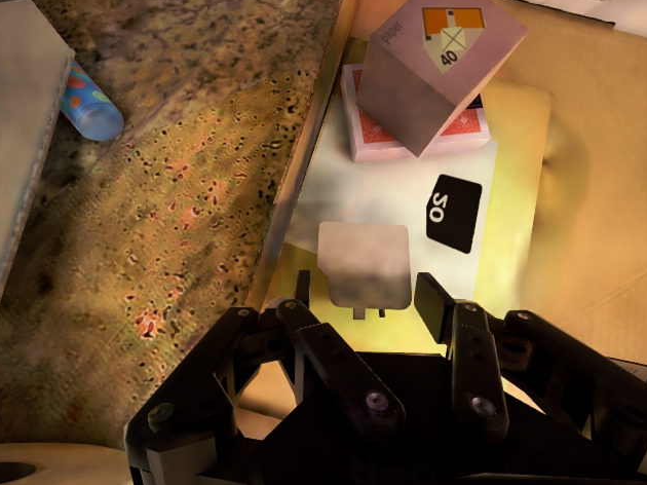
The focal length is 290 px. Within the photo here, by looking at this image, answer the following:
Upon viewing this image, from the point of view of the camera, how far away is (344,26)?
0.237 m

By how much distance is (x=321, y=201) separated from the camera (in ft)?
0.656

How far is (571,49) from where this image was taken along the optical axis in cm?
25.9

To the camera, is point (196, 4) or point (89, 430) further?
point (196, 4)

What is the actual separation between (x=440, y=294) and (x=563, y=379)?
5.1cm

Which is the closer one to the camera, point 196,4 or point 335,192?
point 335,192

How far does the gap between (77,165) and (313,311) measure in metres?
0.220

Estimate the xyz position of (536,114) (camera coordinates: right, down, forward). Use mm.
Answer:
(160, -96, 218)

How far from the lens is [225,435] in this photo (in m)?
0.068

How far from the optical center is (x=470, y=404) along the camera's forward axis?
68 mm

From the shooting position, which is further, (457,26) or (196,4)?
(196,4)

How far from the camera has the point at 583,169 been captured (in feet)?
0.781

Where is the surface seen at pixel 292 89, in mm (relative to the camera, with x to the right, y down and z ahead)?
(-27, -130, 246)

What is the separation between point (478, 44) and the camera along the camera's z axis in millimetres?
143

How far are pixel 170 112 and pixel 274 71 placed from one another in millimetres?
94

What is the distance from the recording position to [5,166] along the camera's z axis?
157mm

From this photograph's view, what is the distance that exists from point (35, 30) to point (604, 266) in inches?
16.82

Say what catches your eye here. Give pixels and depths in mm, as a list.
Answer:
- colorful cylinder [94, 120]: 210 mm
- pale pink box [407, 88]: 150 mm
